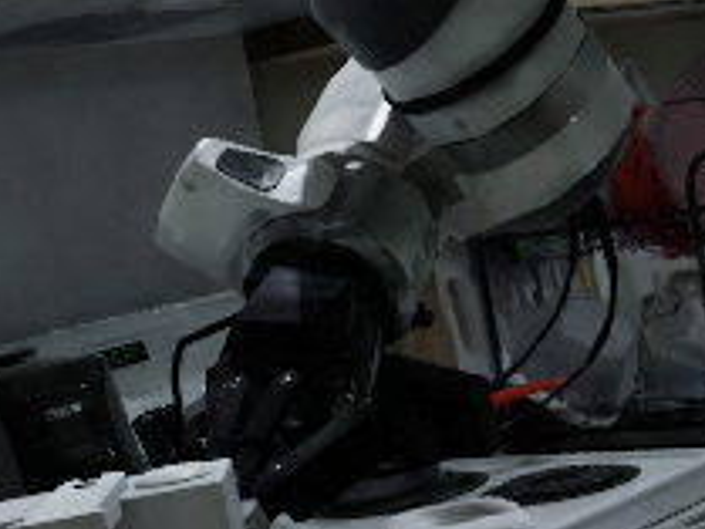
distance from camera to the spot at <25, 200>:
7.5 ft
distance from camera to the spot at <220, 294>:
7.8 ft
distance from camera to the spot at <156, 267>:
7.9 ft
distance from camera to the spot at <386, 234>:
2.9 ft
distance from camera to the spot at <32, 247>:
7.4 ft
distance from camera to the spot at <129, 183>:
7.8 ft
